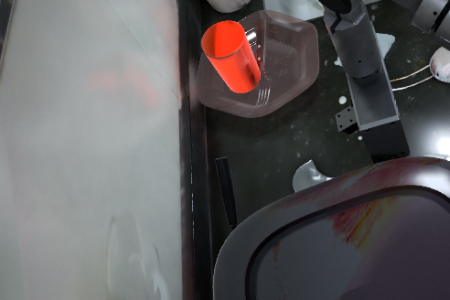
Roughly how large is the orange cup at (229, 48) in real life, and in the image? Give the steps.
True span ≈ 12.9 cm
Opposite edges: (213, 24), (255, 87)
Span in pixels = √((255 - 213)² + (87 - 24)²) = 76 px
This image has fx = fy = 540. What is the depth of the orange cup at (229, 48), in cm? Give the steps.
Depth = focal length · true span / span in pixels = 540 · 12.9 / 76 = 91.7 cm
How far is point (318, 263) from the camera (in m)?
0.463
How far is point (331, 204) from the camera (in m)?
0.491
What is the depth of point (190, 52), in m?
0.953
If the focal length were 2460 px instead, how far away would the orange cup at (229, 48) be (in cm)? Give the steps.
Depth = focal length · true span / span in pixels = 2460 · 12.9 / 76 = 417.6 cm
